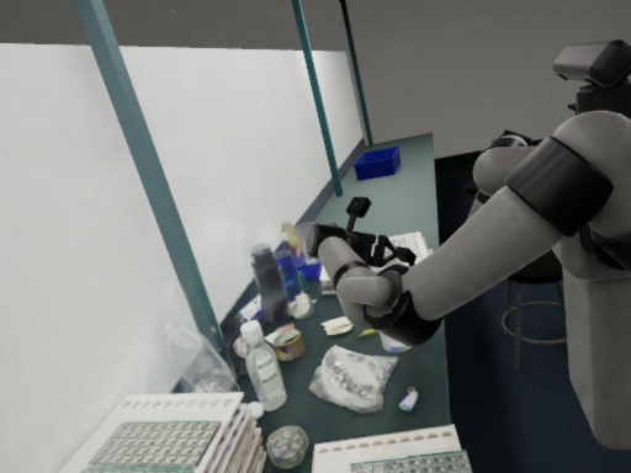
I'm trying to figure out if the white tray near x=369, y=440 or the short cream cylinder near x=300, y=307 is closer to the camera. Which?
=> the white tray
Between the white tray near x=369, y=440 and the short cream cylinder near x=300, y=307, how far is it in centimetres?
=> 60.1 centimetres
how about point x=378, y=221, is it farther than 300 centimetres from the camera
Return a boolean.
=> false
Please give distance of point x=346, y=261 from point x=319, y=419. (Unit: centimetres)
=> 50.5 centimetres
How far into the scene is point x=319, y=419, counting from the camera in centimetres?
=> 102.1 centimetres
Guess how far point x=392, y=384 is from the lens. (Unit: centimetres)
=> 107.2 centimetres
Estimate the true distance between point x=378, y=221 and point x=460, y=380. (Unit: centimetres)
=> 84.0 centimetres
